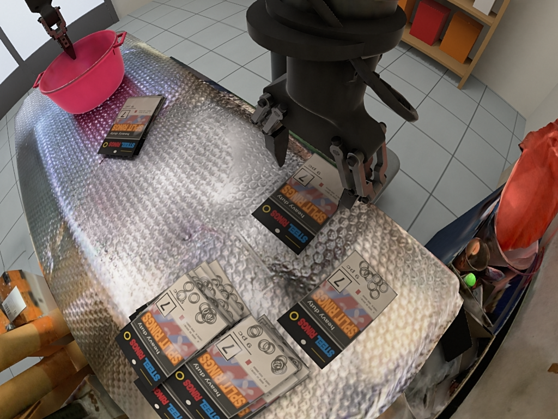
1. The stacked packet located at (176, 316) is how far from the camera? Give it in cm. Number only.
23.0
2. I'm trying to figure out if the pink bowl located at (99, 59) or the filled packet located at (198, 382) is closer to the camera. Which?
filled packet
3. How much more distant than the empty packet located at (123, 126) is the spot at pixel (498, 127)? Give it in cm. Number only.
95.5
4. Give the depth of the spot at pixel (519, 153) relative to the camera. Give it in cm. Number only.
122.3
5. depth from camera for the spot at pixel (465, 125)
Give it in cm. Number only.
128.6
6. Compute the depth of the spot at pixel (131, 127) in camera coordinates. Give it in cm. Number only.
33.9
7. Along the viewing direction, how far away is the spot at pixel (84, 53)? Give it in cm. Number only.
37.4
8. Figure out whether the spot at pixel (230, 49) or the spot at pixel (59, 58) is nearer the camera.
spot at pixel (59, 58)
